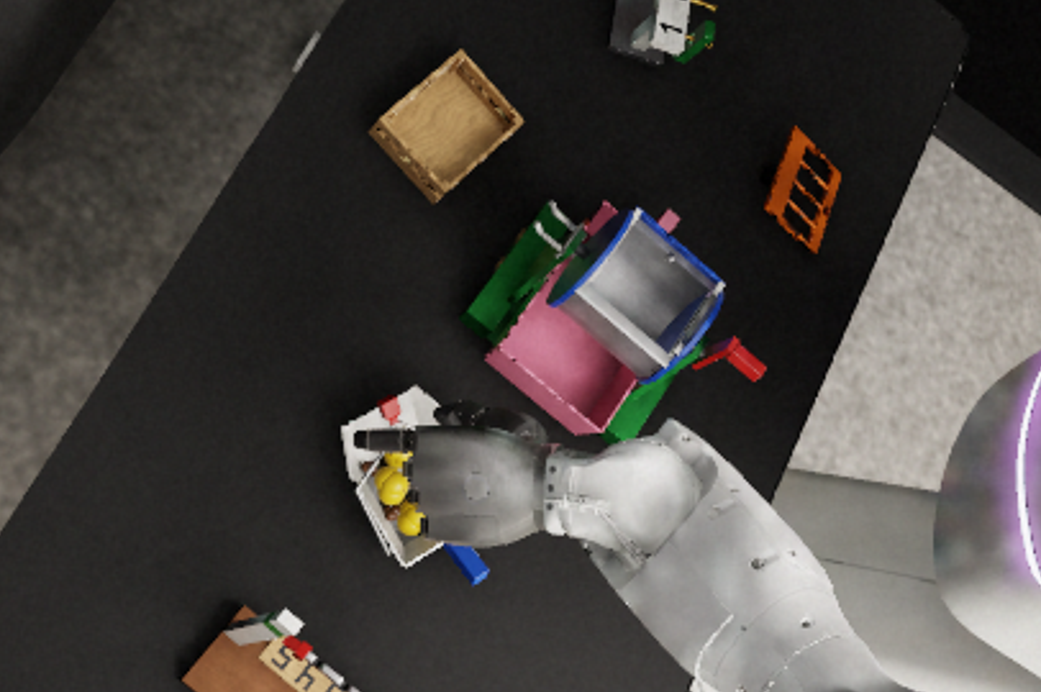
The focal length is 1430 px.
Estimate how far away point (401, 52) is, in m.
1.337
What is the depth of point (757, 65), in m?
1.491
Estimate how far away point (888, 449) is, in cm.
241.4
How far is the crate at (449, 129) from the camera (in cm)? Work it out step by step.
Actual span ≈ 11.8 cm
Edge pixels: (400, 167), (492, 84)
Span in pixels = √((492 - 400)² + (167 - 84)²) = 124 px
Distance = focal length × actual span / span in pixels = 1430 × 11.8 / 124 = 136.1 cm
